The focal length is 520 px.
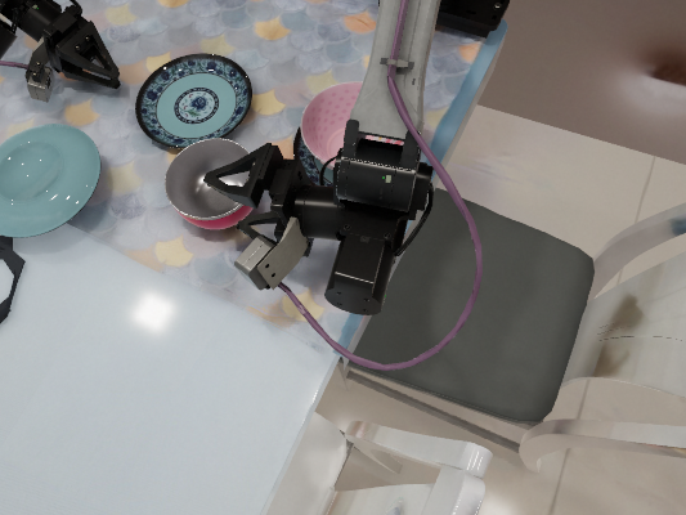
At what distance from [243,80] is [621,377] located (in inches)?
27.61

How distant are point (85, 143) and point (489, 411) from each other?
0.766 metres

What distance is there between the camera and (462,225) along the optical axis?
1039mm

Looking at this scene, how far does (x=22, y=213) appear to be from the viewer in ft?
2.165

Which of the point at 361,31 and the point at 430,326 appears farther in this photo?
the point at 430,326

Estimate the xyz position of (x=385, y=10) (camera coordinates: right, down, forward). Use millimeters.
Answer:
(34, -199, 425)

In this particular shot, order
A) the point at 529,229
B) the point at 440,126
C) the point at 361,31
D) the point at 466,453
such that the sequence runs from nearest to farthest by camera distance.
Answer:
the point at 466,453 < the point at 440,126 < the point at 361,31 < the point at 529,229

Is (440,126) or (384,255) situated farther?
(440,126)

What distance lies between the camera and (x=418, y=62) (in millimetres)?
430

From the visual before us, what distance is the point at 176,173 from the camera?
0.703 metres

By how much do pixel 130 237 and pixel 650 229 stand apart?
800mm

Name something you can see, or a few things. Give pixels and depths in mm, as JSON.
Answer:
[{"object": "white chair", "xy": [655, 334], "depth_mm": 740}]

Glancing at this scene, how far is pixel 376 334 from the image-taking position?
96.1 cm

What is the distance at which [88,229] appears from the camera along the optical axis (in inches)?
28.52

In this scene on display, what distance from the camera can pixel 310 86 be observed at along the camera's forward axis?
2.654 ft

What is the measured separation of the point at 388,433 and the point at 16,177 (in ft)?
1.944

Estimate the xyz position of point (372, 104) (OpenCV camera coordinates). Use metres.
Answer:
(0.025, -0.128, 0.442)

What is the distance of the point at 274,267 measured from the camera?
0.534m
